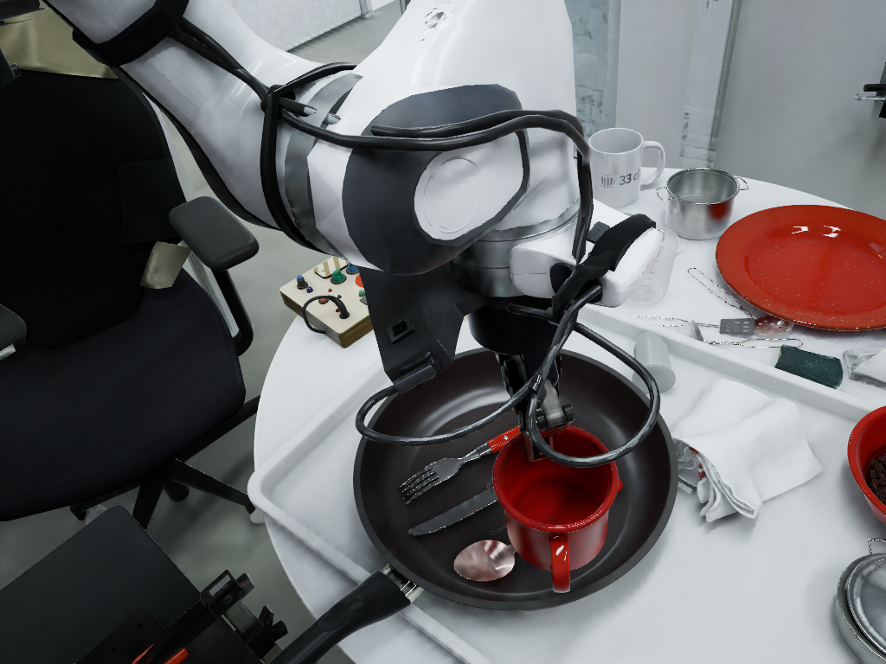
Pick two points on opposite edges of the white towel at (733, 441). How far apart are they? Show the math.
Actual size ≈ 12.8 cm
Opposite edges: (702, 395), (772, 497)
Size in pixels = √((772 - 702)² + (497 - 395)²) = 124 px
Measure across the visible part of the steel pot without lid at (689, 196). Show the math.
Actual size ≈ 10.1 cm
Opposite edges: (666, 184), (730, 218)
Size in pixels = √((730 - 666)² + (218 - 184)²) = 72 px
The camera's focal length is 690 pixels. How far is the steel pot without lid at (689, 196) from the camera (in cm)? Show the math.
Distance = focal length · actual size / size in pixels = 690 · 10.1 / 72 = 96.8 cm
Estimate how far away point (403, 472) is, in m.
0.736
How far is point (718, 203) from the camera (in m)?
0.931
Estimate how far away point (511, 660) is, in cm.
58.6
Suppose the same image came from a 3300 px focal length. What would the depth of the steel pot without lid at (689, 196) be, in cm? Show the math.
Distance = focal length · actual size / size in pixels = 3300 · 10.1 / 72 = 462.9 cm
